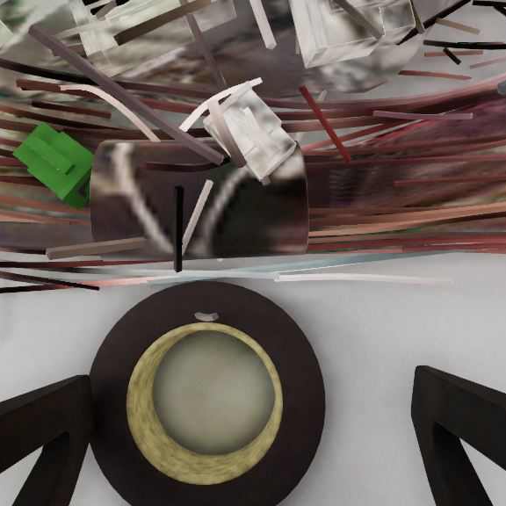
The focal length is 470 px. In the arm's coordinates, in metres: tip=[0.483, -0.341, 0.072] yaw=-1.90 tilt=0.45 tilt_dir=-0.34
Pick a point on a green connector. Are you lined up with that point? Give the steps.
Green connector: at (60, 153)
Where the gripper would land: (253, 382)
Error right in the image ≈ -0.050 m
Error up in the image ≈ 0.062 m
Image right, in the arm's axes = (cos(yaw), sin(yaw)) = (cos(-1.90), sin(-1.90)) = (-0.323, -0.946)
Image up, in the arm's axes = (-sin(yaw), cos(yaw)) = (0.946, -0.323)
Move = error right × image right + error up × image up = -0.050 × (-0.323, -0.946) + 0.062 × (0.946, -0.323) = (0.075, 0.027) m
Target = tip + move = (0.483, -0.341) + (0.075, 0.027) = (0.558, -0.314) m
Length of the move = √(0.075² + 0.027²) = 0.080 m
Lined up (within 0.02 m)? 0.080 ≥ 0.02, so no
